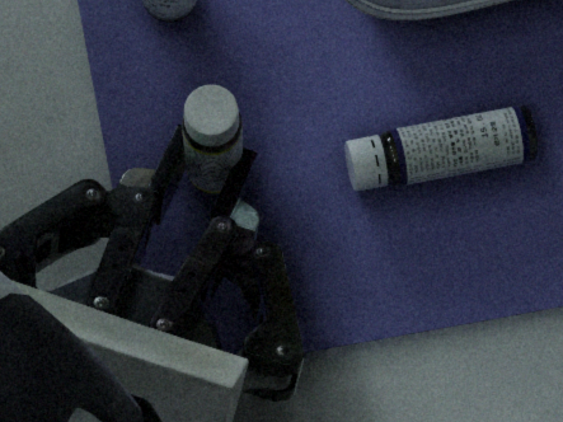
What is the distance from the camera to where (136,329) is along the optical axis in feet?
2.995

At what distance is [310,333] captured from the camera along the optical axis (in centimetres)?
108.8

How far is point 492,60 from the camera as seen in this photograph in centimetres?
112.4

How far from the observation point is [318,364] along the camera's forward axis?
1087 mm

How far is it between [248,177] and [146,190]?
0.150 ft

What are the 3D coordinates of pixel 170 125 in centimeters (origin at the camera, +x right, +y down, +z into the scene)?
(-4.6, -3.6, 111.1)

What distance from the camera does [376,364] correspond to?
108.8 centimetres

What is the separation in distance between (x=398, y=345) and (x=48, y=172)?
0.533 ft

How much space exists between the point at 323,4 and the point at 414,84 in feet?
0.172

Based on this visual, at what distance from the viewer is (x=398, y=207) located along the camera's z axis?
43.50 inches

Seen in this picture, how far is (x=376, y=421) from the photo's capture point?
108.1 centimetres

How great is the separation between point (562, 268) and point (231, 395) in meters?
0.247

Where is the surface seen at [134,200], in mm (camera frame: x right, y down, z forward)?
(-58, -4, 1051)

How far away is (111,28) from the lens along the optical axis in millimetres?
1122

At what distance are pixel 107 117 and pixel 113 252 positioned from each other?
9.9cm

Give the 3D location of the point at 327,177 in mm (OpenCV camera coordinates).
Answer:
(19, -14, 1107)

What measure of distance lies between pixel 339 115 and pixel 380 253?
0.205ft

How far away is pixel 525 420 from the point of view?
108.4cm
